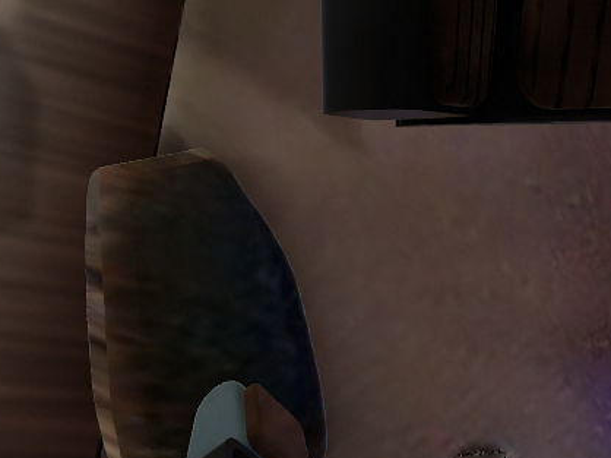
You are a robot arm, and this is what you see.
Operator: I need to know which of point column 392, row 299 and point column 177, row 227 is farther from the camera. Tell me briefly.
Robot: It would be point column 392, row 299.
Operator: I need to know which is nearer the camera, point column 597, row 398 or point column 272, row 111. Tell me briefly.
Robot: Point column 272, row 111 is closer to the camera.
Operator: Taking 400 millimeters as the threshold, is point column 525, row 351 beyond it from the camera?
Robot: No
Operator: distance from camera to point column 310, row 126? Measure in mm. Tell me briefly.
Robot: It's about 204 millimeters away.
